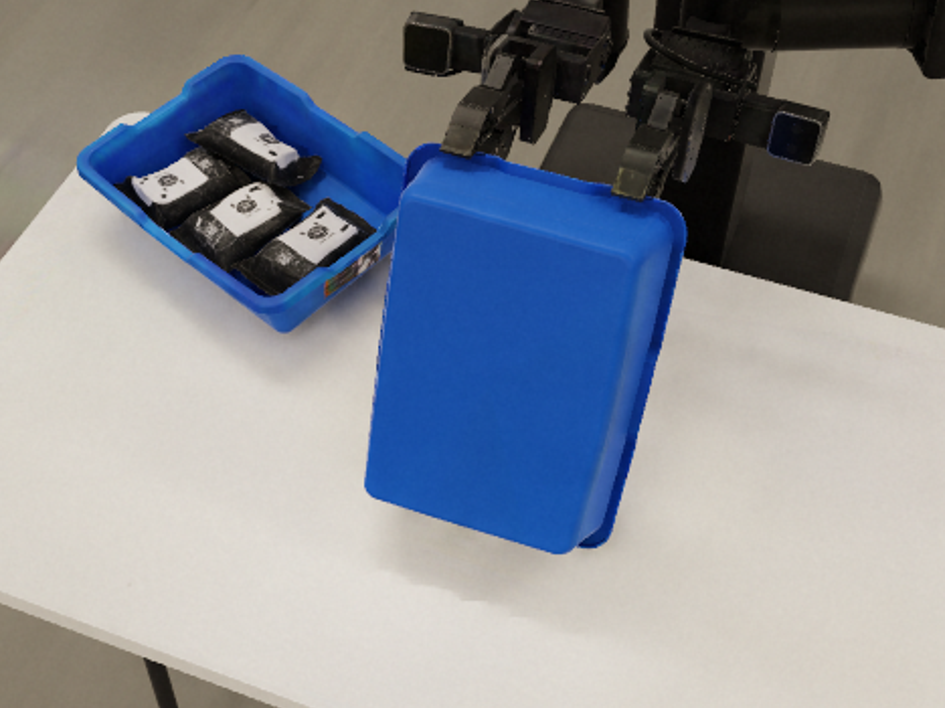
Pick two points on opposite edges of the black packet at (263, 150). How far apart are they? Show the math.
Physical size ≈ 12.1 cm
Edges: (212, 123), (311, 176)
Size in pixels = sqrt((311 - 212)^2 + (176 - 123)^2) = 112 px
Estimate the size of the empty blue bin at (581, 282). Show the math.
Physical size ≈ 29.8 cm
Edges: (465, 527), (553, 174)
Size in pixels = sqrt((553 - 465)^2 + (527 - 174)^2) = 364 px
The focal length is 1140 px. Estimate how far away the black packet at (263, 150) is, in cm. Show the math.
Distance = focal length * physical size / size in pixels = 1140 * 12.1 / 112 = 123.2 cm
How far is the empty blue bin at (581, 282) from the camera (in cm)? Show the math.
Distance = focal length * physical size / size in pixels = 1140 * 29.8 / 364 = 93.3 cm
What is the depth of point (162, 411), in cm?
112.5
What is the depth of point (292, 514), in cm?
106.4
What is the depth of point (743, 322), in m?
1.171
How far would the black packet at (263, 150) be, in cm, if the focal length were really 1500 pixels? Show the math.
Distance = focal length * physical size / size in pixels = 1500 * 12.1 / 112 = 162.1 cm
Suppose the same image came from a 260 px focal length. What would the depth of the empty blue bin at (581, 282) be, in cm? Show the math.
Distance = focal length * physical size / size in pixels = 260 * 29.8 / 364 = 21.3 cm
